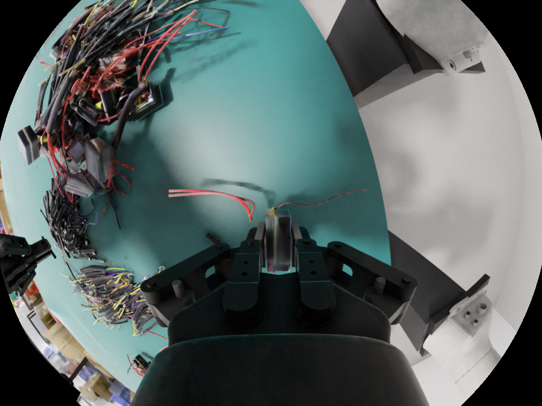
How far away does the grey box at pixel [100, 158] sit from the point where this was shot? Approx. 122 mm.
Between pixel [294, 312] and the grey module at pixel [280, 249], which is at greater depth? The grey module at pixel [280, 249].
the camera and pixel [265, 107] more than 400 mm apart? No.
how far away is pixel [109, 285] from the camera in this shot Approx. 218 mm.
How far is pixel [109, 285] to pixel [265, 107]? Approx. 354 mm.
Pixel [328, 43] or pixel [174, 194], farther from camera? Pixel [328, 43].
